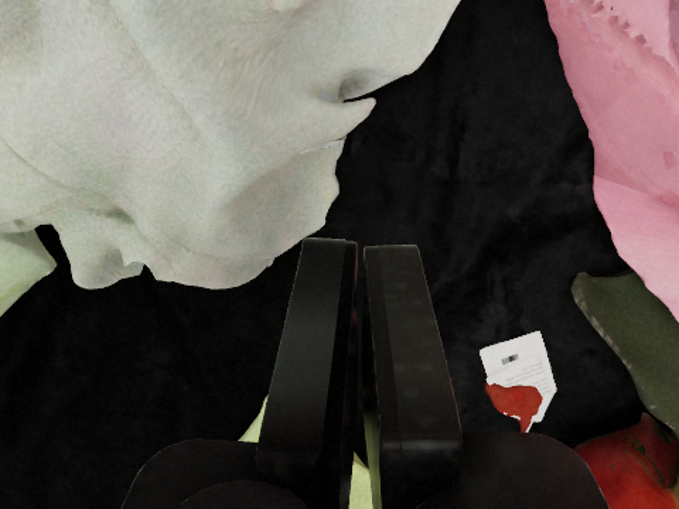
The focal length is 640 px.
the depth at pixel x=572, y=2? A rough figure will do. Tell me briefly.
It's 24 cm away.

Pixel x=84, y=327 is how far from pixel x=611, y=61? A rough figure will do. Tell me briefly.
About 26 cm.

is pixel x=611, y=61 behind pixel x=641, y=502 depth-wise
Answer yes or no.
No.

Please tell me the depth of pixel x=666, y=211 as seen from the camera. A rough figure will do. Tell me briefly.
It's about 27 cm away.

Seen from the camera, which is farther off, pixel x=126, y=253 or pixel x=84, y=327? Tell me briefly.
Pixel x=84, y=327 is further away.

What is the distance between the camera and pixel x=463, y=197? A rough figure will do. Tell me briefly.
I'd say 29 cm.

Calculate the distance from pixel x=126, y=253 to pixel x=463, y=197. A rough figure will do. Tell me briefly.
approx 15 cm

